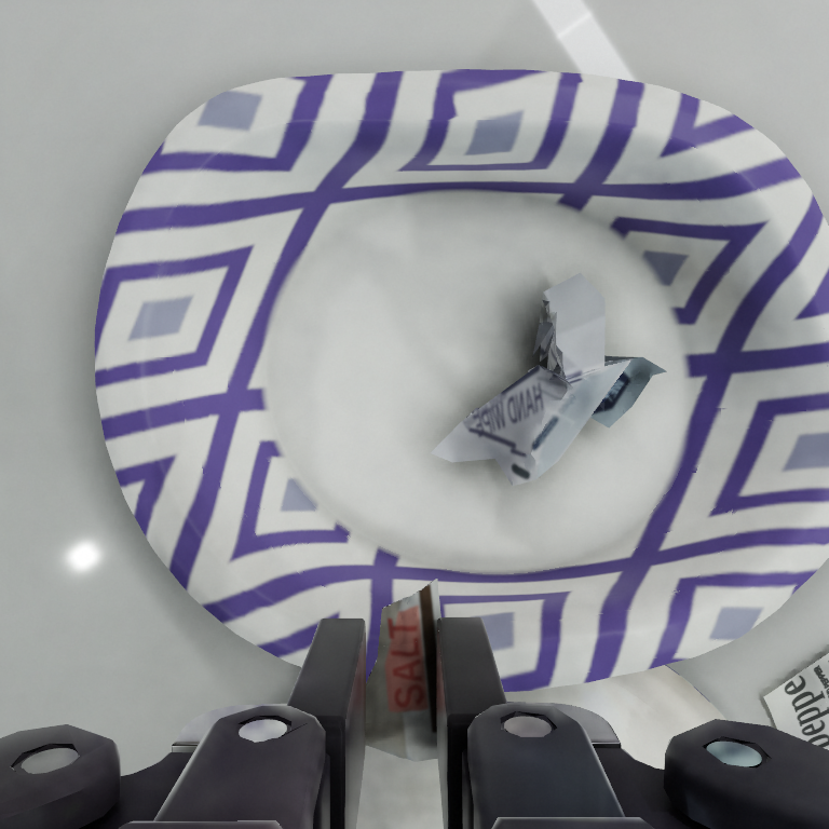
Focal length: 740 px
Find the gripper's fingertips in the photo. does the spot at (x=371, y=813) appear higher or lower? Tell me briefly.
In the photo, the spot at (x=371, y=813) appears lower than the gripper's fingertips.
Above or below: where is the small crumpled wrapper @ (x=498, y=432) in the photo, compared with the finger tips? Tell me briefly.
In the photo, the small crumpled wrapper @ (x=498, y=432) is above the finger tips.
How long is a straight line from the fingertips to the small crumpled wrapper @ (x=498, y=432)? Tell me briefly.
Around 2.6 inches to the small crumpled wrapper @ (x=498, y=432).
